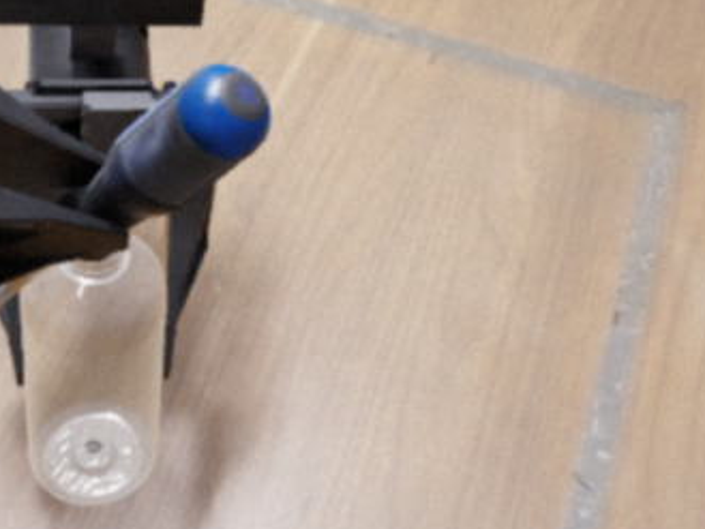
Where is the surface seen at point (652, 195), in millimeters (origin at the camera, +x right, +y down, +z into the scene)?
(186, -42, 920)

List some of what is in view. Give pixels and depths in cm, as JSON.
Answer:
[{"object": "clear bottle", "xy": [114, 300], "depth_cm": 63.1}, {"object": "screwdriver", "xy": [163, 172], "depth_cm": 50.1}]

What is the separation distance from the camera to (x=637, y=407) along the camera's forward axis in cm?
81.8

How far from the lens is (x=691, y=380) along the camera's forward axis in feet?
2.731

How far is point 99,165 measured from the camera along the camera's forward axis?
54.3 centimetres

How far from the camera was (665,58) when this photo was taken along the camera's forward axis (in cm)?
100.3

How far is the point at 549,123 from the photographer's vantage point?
953 mm

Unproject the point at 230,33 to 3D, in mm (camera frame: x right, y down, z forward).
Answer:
(-81, -153, 982)

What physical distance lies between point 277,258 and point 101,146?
0.215m

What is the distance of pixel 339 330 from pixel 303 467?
9.0 cm

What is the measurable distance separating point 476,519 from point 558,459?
0.192 ft

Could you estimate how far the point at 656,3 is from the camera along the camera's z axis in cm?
104.0

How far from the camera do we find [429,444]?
2.600ft

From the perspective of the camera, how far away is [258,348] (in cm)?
82.3
